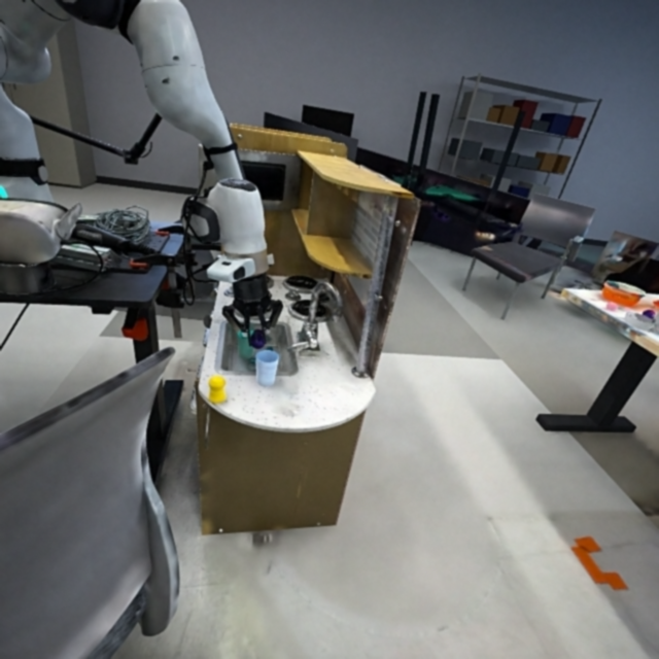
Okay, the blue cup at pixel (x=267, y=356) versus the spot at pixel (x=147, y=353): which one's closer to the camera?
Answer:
the blue cup at pixel (x=267, y=356)
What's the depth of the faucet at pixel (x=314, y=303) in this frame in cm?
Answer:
89.8 cm
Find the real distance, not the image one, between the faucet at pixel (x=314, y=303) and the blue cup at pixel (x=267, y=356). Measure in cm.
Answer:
18.0 cm
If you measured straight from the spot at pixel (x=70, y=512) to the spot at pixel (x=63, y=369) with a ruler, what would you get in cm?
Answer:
146.8 cm
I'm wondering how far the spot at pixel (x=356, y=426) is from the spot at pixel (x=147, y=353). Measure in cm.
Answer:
63.7 cm
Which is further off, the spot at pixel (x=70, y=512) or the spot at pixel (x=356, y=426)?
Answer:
the spot at pixel (x=356, y=426)
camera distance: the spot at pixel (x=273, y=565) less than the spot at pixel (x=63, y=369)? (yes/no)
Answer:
yes
